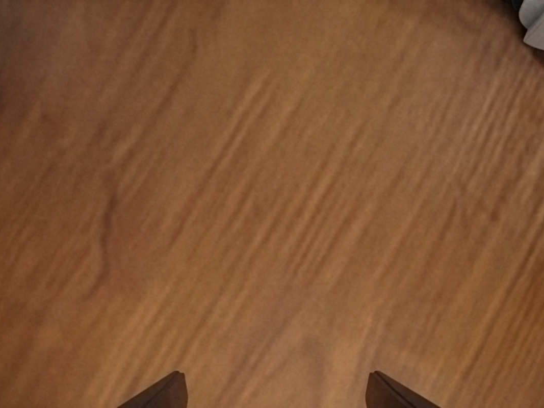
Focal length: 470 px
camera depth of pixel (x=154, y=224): 18 centimetres
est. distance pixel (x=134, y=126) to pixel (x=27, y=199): 5 centimetres
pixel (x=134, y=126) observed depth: 18 centimetres
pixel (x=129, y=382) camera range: 18 centimetres
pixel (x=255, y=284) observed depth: 18 centimetres
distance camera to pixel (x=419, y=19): 19 centimetres
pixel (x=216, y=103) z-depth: 18 centimetres
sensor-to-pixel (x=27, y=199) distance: 18 centimetres
